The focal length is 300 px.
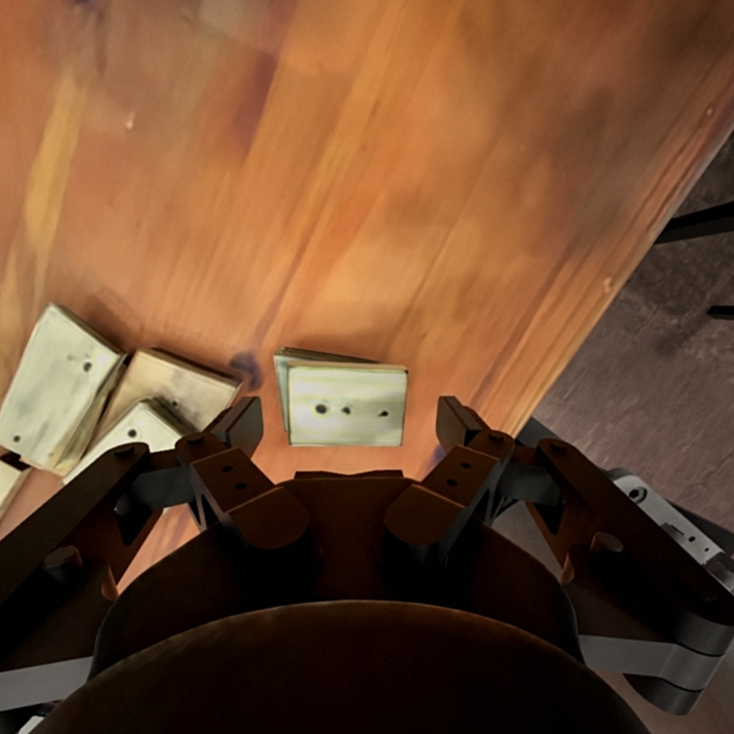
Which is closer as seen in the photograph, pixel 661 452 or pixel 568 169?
pixel 568 169

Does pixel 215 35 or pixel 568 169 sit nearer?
pixel 215 35

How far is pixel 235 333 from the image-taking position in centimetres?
18.5

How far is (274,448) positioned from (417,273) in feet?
0.488

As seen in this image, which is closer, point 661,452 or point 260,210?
point 260,210

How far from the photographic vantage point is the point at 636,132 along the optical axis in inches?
6.57

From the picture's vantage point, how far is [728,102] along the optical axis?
0.542 feet

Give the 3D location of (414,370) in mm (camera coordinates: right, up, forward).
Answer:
(31, -3, 198)

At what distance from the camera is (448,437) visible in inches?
5.10

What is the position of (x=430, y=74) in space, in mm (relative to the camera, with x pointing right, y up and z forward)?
(32, 145, 155)

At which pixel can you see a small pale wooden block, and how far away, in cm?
[311, 393], 16.1 cm

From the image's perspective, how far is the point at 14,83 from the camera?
14.8 cm

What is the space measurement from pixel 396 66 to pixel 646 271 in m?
1.217

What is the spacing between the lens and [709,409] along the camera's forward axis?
45.18 inches

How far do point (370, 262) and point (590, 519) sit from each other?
15.4 centimetres

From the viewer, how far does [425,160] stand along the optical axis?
0.165m

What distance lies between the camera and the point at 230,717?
0.019 meters

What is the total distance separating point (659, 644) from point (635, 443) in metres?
1.525
